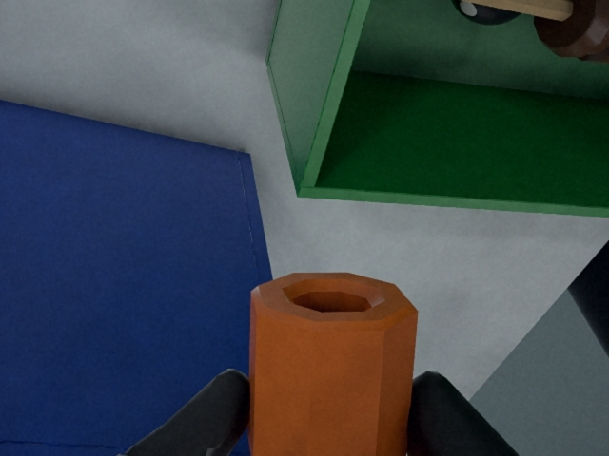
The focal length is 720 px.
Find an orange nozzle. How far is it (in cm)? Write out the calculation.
Location: (303, 394)
Endpoints: (249, 363), (413, 366)
Apparent span = sqrt((413 - 249)^2 + (366 - 363)^2) = 164 px
Actual span: about 2.3 cm
Distance from the camera = focal length * actual span / apparent span = 720 * 2.3 / 164 = 10.1 cm
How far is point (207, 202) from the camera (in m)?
0.235
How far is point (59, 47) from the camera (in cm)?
22.6
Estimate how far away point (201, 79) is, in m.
0.242
